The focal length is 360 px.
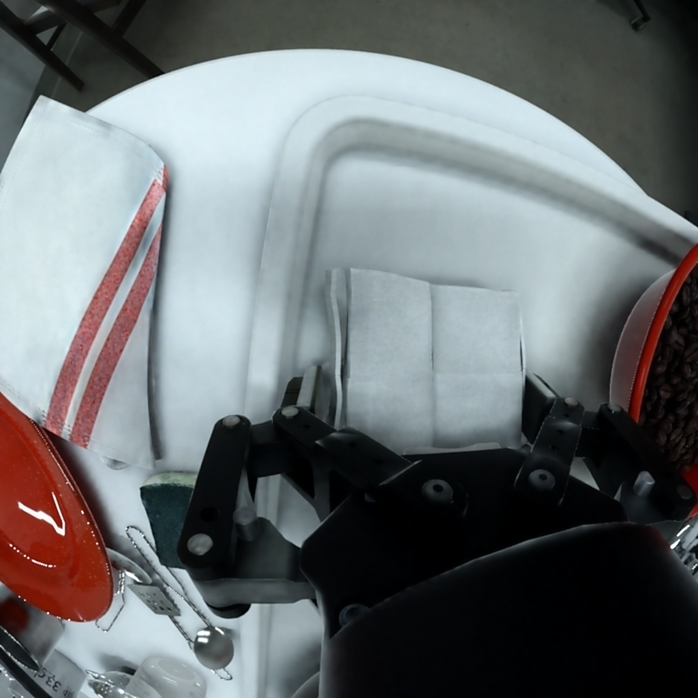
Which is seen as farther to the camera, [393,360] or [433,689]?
[393,360]

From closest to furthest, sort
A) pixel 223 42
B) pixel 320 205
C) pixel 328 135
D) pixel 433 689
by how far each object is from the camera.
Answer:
pixel 433 689
pixel 328 135
pixel 320 205
pixel 223 42

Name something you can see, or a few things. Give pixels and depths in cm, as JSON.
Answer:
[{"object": "red striped cloth", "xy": [63, 278], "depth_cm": 12.2}, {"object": "chair", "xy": [141, 61], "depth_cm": 57.6}, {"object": "red bowl", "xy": [646, 330], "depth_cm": 12.2}]

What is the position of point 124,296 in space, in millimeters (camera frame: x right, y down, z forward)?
(-100, -23, 137)

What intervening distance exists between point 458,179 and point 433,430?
113 mm

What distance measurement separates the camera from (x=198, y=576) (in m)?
0.059

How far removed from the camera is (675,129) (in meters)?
0.781

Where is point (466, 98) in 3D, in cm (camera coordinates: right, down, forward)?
(6.0, -12.8, 14.6)

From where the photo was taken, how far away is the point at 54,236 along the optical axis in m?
0.118

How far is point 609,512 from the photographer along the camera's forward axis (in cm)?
6.7

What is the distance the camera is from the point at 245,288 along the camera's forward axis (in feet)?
0.532

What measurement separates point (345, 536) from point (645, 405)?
190 mm

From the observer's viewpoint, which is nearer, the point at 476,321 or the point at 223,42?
the point at 476,321

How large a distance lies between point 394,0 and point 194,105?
112.2 cm

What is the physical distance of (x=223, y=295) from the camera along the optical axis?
0.533ft

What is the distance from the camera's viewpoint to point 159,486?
165mm

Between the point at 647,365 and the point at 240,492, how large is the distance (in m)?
0.154

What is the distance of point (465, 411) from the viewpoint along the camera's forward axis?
135 millimetres
